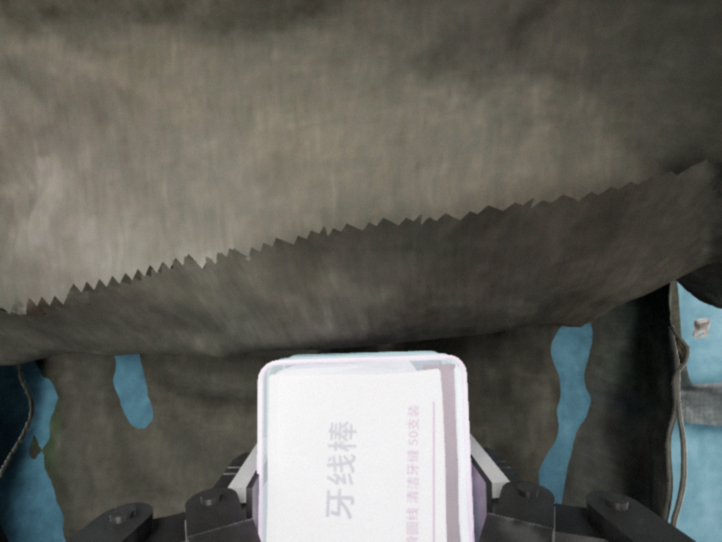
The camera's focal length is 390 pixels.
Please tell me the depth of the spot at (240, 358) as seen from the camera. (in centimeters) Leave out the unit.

19.6

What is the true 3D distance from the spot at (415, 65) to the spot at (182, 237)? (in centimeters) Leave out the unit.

7.4

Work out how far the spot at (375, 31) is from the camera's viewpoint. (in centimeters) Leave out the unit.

9.3

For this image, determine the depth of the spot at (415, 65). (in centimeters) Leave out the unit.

9.4

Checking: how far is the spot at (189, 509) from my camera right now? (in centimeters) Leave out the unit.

9.2

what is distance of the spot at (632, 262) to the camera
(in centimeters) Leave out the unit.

10.8

